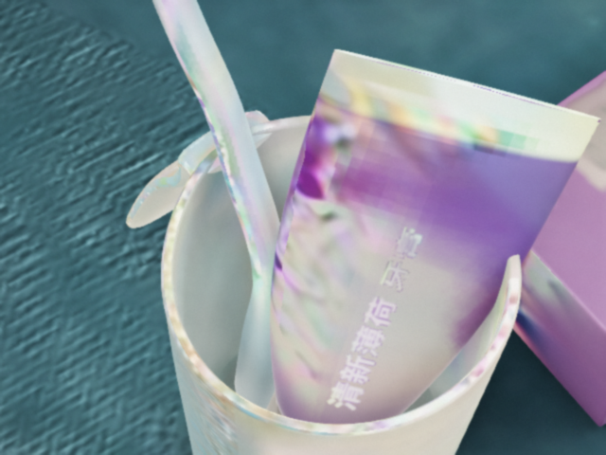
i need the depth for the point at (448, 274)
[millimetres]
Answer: roughly 482 mm
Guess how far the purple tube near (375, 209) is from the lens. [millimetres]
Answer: roughly 472 mm
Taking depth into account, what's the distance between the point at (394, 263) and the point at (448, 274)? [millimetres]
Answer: roughly 13 mm
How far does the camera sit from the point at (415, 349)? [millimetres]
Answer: roughly 499 mm
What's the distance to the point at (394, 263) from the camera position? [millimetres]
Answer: roughly 481 mm
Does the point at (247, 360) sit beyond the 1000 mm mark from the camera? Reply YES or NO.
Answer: NO
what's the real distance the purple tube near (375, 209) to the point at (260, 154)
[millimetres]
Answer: roughly 42 mm
